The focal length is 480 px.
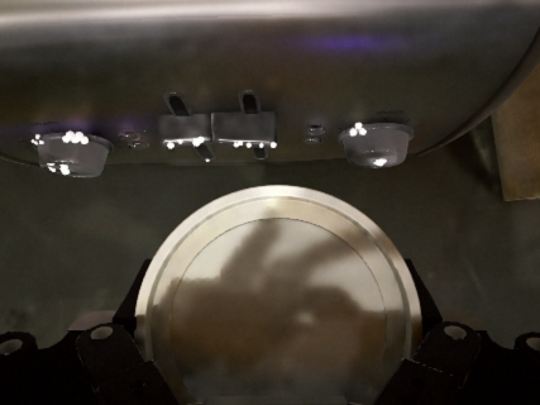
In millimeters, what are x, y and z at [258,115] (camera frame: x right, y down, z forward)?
(-6, -43, 238)

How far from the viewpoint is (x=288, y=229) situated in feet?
0.433

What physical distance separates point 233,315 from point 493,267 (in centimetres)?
29.1

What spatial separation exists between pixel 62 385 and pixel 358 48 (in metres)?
0.152

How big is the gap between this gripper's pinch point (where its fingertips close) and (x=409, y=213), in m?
0.217

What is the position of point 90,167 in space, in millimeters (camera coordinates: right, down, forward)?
(-97, -19, 262)

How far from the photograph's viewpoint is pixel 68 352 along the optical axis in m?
0.121

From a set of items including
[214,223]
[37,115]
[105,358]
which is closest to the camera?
[105,358]

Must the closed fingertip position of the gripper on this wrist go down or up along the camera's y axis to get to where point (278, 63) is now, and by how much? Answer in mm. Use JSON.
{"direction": "up", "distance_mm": 80}

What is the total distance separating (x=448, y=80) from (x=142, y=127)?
0.152 meters

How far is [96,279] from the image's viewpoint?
36.9 cm

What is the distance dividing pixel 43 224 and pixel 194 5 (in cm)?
26.1

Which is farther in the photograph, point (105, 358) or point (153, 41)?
point (153, 41)

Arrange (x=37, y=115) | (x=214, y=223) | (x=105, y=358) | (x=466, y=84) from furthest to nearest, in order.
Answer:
(x=37, y=115), (x=466, y=84), (x=214, y=223), (x=105, y=358)

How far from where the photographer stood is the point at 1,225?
0.375m

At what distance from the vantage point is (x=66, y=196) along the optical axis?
374 mm

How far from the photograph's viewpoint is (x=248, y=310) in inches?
5.15

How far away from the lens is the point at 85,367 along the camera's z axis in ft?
0.364

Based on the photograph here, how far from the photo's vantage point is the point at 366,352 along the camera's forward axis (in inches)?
5.10

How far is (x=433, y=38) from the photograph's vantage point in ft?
0.601

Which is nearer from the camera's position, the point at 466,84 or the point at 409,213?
the point at 466,84

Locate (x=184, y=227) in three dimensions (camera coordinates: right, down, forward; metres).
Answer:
(-0.023, 0.007, 0.130)

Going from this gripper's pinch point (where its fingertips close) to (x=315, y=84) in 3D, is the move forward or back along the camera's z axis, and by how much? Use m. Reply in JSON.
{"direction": "forward", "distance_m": 0.036}

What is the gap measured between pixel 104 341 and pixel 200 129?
141mm

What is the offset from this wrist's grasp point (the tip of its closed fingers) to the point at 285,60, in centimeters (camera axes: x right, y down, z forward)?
(0.3, -8.1, 2.1)

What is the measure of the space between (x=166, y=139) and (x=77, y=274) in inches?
7.15
